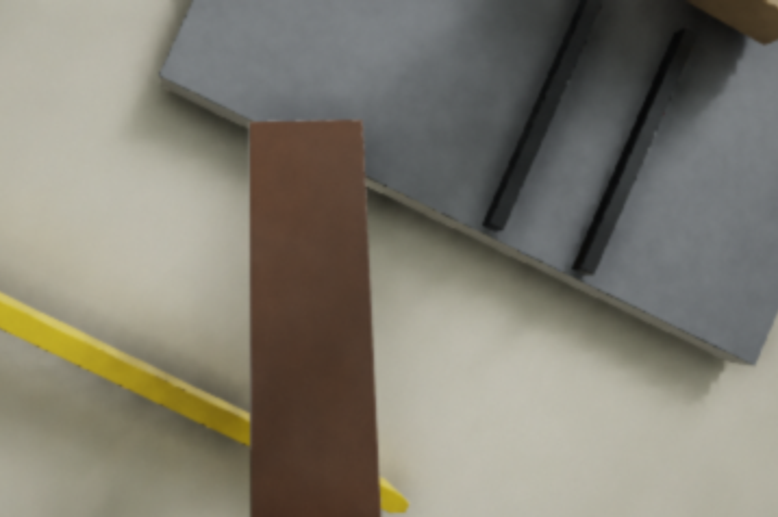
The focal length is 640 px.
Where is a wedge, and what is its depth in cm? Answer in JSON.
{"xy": [307, 439], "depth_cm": 12.1}
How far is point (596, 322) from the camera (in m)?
0.195
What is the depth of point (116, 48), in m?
0.173
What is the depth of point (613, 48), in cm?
18.1
